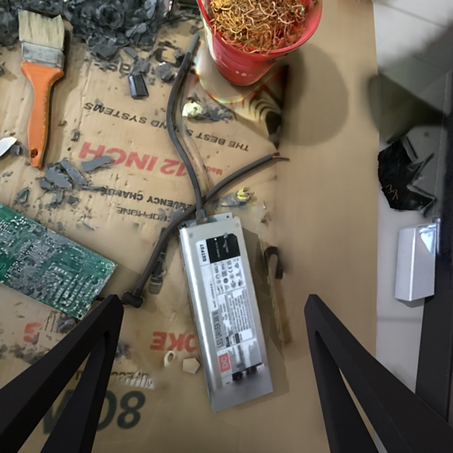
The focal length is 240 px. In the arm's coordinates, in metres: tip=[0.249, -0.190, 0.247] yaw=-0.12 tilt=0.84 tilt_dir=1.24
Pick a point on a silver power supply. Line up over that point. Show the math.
Silver power supply: at (240, 361)
Spot straight below the gripper: (188, 272)
Offset right in the image: about 0.066 m
Offset up in the image: about -0.109 m
Image right, in the arm's axes = (cos(yaw), sin(yaw)) = (cos(-0.12), sin(-0.12)) = (0.993, -0.120)
Image up, in the arm's axes = (-sin(yaw), cos(yaw)) = (0.120, 0.993)
Move = offset right * image right + offset up * image up = 0.066 * (0.993, -0.120) + (-0.109) * (0.120, 0.993) = (0.052, -0.116) m
New position = tip + move = (0.249, -0.190) + (0.052, -0.116) = (0.301, -0.306) m
Distance to move = sqrt(0.052^2 + (-0.116)^2) = 0.127 m
Lined up before the move (within 0.02 m)? 0.127 >= 0.02, so no
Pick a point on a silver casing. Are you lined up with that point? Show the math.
Silver casing: at (422, 266)
Spot straight below the gripper: (188, 272)
Offset right in the image: about 0.374 m
Offset up in the image: about 0.002 m
Image right, in the arm's axes = (cos(yaw), sin(yaw)) = (cos(-0.12), sin(-0.12)) = (0.993, -0.120)
Image up, in the arm's axes = (-sin(yaw), cos(yaw)) = (0.120, 0.993)
Move = offset right * image right + offset up * image up = 0.374 * (0.993, -0.120) + 0.002 * (0.120, 0.993) = (0.372, -0.043) m
New position = tip + move = (0.249, -0.190) + (0.372, -0.043) = (0.621, -0.233) m
Distance to move = sqrt(0.372^2 + (-0.043)^2) = 0.374 m
Lined up (within 0.02 m)? 0.374 >= 0.02, so no
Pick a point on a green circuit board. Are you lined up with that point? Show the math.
Green circuit board: at (72, 281)
Spot straight below the gripper: (188, 272)
Offset right in the image: about -0.128 m
Offset up in the image: about -0.008 m
Image right, in the arm's axes = (cos(yaw), sin(yaw)) = (cos(-0.12), sin(-0.12)) = (0.993, -0.120)
Image up, in the arm's axes = (-sin(yaw), cos(yaw)) = (0.120, 0.993)
Move = offset right * image right + offset up * image up = -0.128 * (0.993, -0.120) + (-0.008) * (0.120, 0.993) = (-0.128, 0.007) m
New position = tip + move = (0.249, -0.190) + (-0.128, 0.007) = (0.121, -0.183) m
Distance to move = sqrt((-0.128)^2 + 0.007^2) = 0.128 m
Lined up (within 0.02 m)? 0.128 >= 0.02, so no
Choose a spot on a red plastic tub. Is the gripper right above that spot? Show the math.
Red plastic tub: at (244, 71)
Spot straight below the gripper: (188, 272)
Offset right in the image: about 0.071 m
Offset up in the image: about 0.272 m
Image right, in the arm's axes = (cos(yaw), sin(yaw)) = (cos(-0.12), sin(-0.12)) = (0.993, -0.120)
Image up, in the arm's axes = (-sin(yaw), cos(yaw)) = (0.120, 0.993)
Move = offset right * image right + offset up * image up = 0.071 * (0.993, -0.120) + 0.272 * (0.120, 0.993) = (0.103, 0.262) m
New position = tip + move = (0.249, -0.190) + (0.103, 0.262) = (0.352, 0.072) m
Distance to move = sqrt(0.103^2 + 0.262^2) = 0.282 m
Lined up (within 0.02 m)? 0.282 >= 0.02, so no
